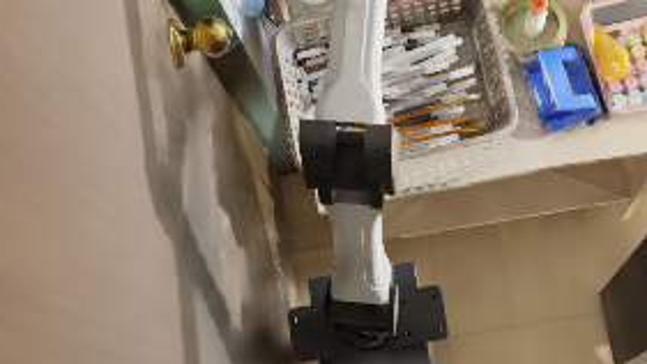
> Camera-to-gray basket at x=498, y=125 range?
151 cm.
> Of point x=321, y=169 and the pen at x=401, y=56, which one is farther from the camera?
The pen at x=401, y=56.
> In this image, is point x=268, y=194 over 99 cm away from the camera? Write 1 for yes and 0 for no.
1
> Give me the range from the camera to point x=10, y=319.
71 cm.
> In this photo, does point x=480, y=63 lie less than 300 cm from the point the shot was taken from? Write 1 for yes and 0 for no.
1
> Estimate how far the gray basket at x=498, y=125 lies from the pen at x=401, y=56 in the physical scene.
16 cm.
